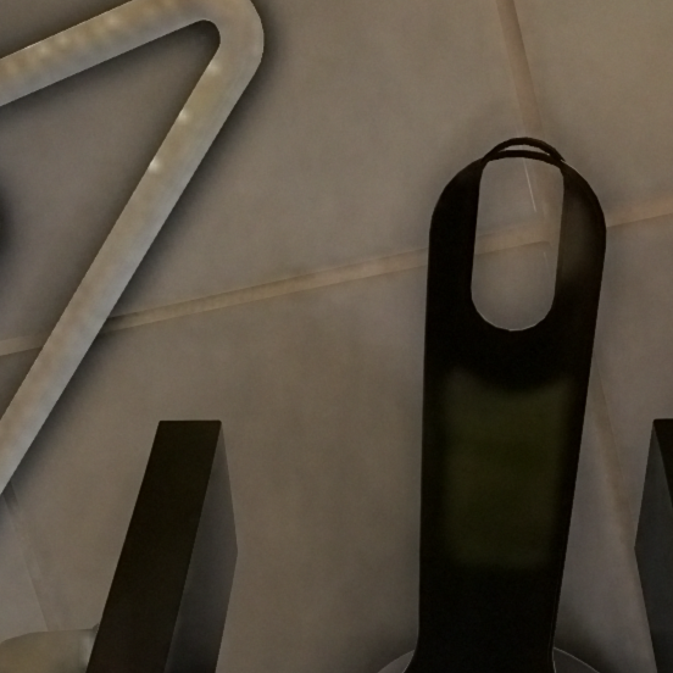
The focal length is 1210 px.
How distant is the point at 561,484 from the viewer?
16.3 centimetres

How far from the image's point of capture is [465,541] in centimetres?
16.8

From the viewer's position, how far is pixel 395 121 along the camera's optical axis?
0.648ft

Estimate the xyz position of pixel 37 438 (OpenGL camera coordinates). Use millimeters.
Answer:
(-55, -19, -230)

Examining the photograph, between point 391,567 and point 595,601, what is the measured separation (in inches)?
1.43

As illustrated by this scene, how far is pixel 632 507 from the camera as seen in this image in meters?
0.20

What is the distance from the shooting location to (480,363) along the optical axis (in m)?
0.16

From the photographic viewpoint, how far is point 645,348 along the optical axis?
196mm

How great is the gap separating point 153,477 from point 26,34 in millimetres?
111

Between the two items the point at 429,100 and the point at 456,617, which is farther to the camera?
the point at 429,100

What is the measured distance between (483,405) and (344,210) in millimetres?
54

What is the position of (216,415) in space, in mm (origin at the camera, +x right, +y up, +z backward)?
(-21, -14, -219)

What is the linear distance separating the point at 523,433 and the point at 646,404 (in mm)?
44

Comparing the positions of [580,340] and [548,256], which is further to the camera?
[548,256]

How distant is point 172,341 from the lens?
21.8cm

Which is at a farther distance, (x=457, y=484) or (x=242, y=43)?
(x=242, y=43)

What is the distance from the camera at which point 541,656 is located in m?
0.17
